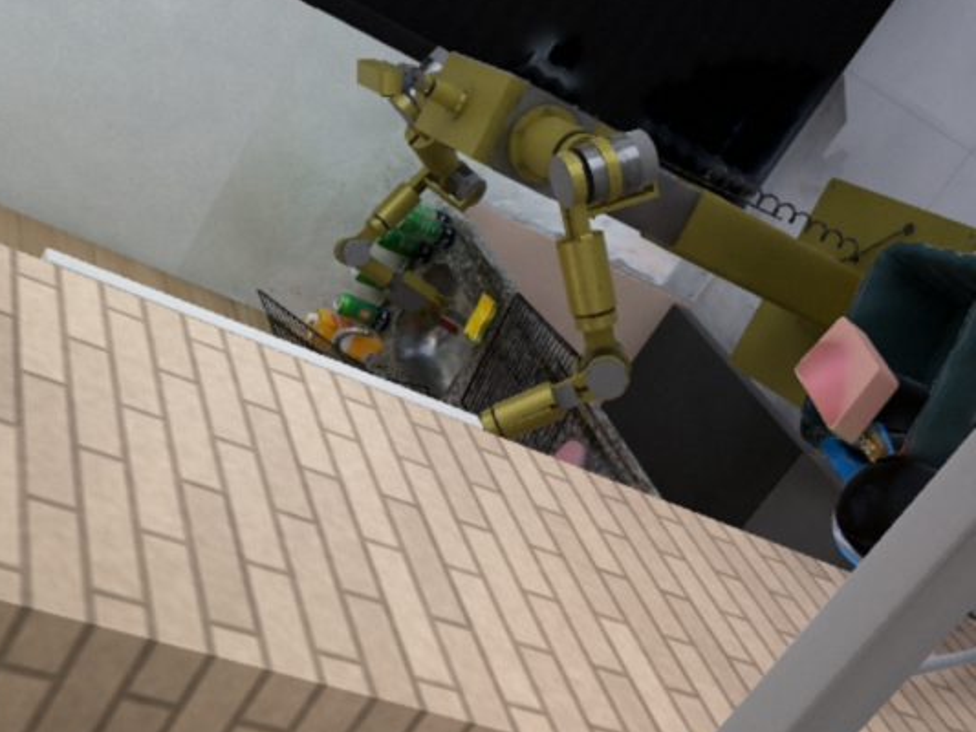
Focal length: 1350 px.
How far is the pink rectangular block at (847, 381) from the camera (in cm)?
265.5
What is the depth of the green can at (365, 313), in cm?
360.7
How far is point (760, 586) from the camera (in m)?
2.16
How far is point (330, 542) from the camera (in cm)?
153.9
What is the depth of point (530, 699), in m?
1.49
